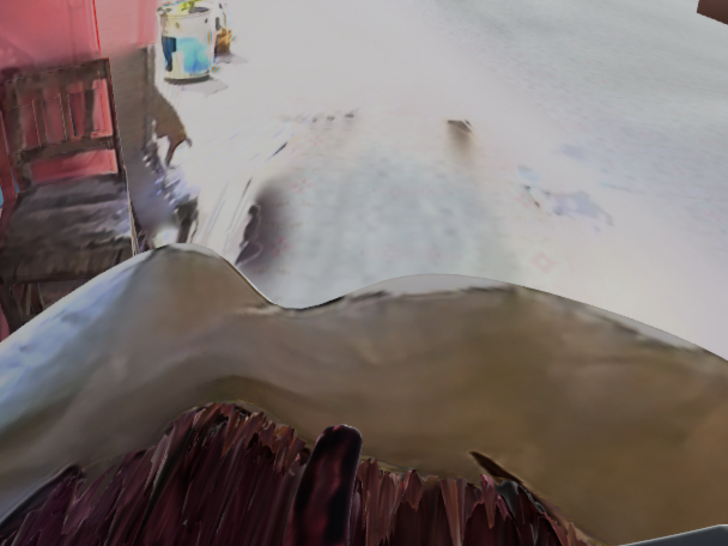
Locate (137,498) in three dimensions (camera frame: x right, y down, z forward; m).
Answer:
(-0.118, 0.118, 0.298)

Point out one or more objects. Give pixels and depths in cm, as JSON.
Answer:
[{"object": "small wooden chair", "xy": [36, 253], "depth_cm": 109.6}]

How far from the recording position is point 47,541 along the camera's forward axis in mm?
259

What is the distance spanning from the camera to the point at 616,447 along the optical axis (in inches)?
10.14

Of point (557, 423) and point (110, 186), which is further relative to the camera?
point (110, 186)

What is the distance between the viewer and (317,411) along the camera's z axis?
32.6 centimetres

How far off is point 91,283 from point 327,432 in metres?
0.149

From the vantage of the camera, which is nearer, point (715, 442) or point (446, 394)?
point (715, 442)

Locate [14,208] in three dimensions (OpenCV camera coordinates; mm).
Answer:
(-764, -135, 1219)

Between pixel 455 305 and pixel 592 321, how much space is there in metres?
0.051

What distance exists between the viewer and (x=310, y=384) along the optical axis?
0.302 m

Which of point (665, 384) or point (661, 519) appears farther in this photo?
point (661, 519)

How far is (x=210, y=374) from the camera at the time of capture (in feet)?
1.202

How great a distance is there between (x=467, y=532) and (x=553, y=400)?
4.58 inches

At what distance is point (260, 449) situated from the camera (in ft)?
1.199

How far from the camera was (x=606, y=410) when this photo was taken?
245mm

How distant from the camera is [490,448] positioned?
30.8cm

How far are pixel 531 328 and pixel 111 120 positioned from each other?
4.255 ft
